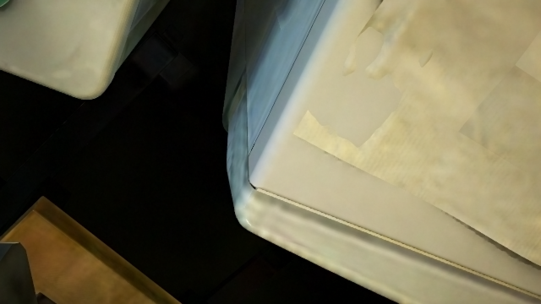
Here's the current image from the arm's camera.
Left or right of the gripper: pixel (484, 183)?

right

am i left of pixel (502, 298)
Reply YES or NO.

YES

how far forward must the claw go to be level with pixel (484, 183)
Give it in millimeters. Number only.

169

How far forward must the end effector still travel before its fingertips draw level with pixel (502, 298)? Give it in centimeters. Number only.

17

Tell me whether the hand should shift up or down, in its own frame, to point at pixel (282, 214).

down

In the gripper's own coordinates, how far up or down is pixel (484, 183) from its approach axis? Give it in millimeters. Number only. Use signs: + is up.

-80

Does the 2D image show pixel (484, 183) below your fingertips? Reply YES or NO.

NO

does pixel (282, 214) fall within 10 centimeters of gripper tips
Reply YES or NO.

NO

